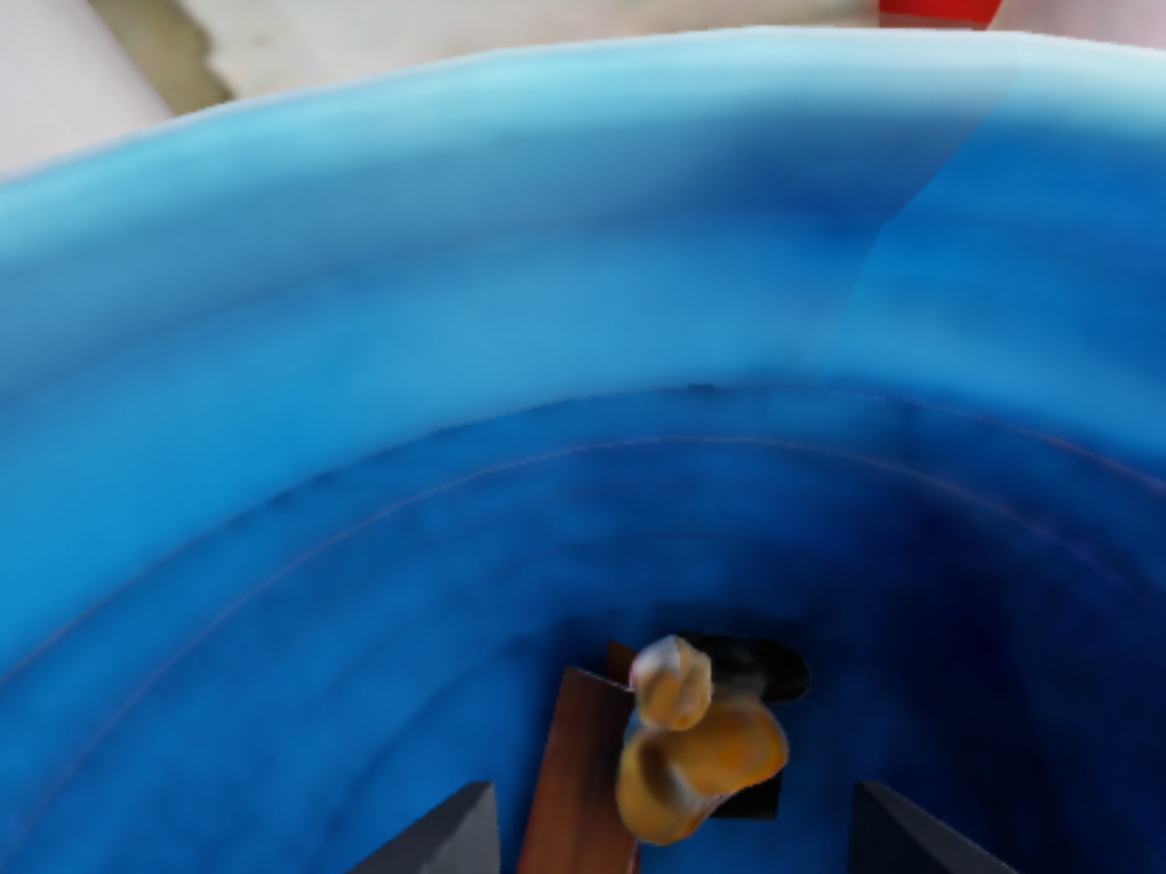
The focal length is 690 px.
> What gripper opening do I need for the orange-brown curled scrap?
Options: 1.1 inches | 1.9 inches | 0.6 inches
1.1 inches
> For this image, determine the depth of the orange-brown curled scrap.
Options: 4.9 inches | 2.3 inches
4.9 inches
